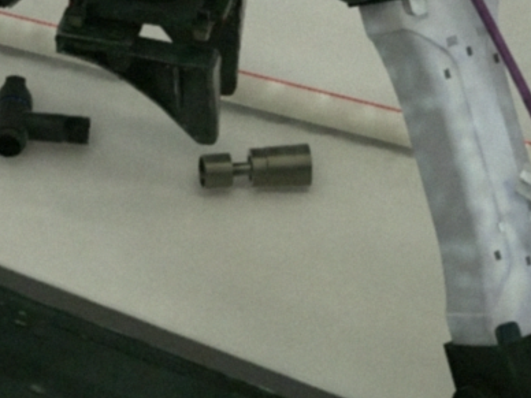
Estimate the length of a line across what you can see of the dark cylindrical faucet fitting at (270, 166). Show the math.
Actual size ≈ 7.6 cm
Edges: (198, 168), (311, 165)
Apparent size = √((311 − 198)² + (168 − 165)²) = 113 px
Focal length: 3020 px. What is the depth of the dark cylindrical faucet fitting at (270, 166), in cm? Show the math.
Depth = focal length × actual size / apparent size = 3020 × 7.6 / 113 = 203.1 cm
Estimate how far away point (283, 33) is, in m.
2.16
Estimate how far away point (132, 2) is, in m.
1.89
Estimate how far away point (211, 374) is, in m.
1.87
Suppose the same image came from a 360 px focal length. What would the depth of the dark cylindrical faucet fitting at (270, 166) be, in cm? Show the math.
Depth = focal length × actual size / apparent size = 360 × 7.6 / 113 = 24.2 cm
